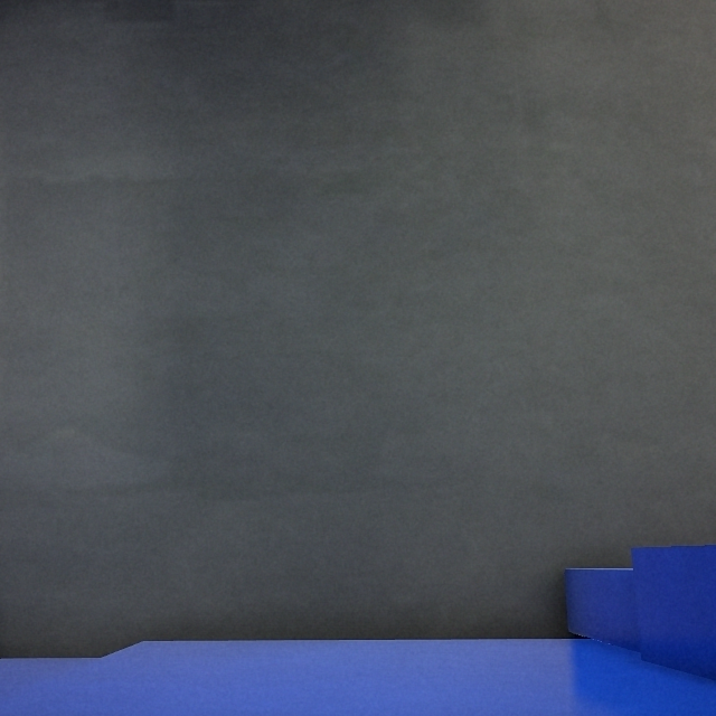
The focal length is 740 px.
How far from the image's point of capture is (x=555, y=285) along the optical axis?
15.2 cm

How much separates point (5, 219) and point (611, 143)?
128 mm

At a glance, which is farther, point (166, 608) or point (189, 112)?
point (189, 112)

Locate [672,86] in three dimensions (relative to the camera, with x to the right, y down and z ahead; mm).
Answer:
(70, -60, 166)

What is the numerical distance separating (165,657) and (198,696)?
34mm

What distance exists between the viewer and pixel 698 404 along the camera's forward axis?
5.77 inches

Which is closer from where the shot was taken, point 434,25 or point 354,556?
point 354,556

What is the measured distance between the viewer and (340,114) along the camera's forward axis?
0.160 metres

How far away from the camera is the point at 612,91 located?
16.4 cm

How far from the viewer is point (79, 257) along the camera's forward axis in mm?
148

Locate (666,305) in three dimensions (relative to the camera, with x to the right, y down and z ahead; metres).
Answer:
(0.063, -0.011, 0.152)

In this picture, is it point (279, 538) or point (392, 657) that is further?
point (279, 538)

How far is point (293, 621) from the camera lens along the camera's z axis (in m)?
0.133

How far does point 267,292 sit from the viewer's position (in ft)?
0.487

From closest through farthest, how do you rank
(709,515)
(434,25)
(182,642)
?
(182,642), (709,515), (434,25)

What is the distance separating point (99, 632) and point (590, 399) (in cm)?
10.0

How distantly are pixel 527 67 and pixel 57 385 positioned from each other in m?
0.120

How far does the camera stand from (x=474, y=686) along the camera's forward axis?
0.241 feet

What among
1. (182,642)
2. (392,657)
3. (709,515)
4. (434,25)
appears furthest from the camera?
(434,25)

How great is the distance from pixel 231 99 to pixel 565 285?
0.266ft

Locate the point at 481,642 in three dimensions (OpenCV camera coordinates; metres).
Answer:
(0.020, 0.045, 0.119)

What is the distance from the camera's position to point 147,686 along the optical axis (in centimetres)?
7.4

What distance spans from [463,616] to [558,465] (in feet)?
0.110
